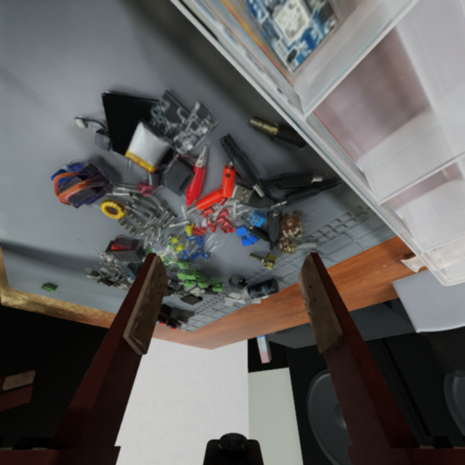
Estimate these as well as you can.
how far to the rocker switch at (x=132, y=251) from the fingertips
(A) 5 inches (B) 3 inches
(A)
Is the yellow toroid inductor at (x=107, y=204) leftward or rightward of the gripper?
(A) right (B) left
(B)
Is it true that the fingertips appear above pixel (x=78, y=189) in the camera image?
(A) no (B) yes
(A)
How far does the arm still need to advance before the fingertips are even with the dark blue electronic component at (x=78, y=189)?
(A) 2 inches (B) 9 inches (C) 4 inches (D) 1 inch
(A)
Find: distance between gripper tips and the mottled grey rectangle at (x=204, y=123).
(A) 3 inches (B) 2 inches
(A)
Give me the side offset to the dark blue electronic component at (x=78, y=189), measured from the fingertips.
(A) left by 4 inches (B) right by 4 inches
(A)
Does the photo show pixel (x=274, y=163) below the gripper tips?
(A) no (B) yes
(A)
